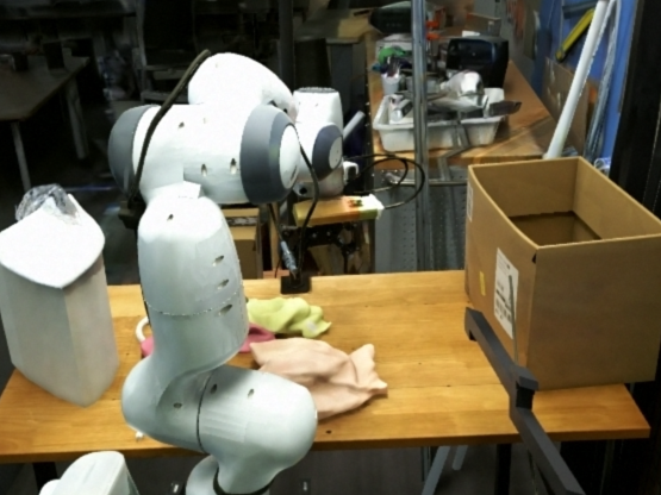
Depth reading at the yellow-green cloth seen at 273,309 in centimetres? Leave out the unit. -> 176
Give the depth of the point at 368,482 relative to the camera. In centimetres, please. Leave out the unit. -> 259
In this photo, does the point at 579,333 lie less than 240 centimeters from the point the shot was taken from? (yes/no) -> yes
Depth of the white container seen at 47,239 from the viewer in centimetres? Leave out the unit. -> 151
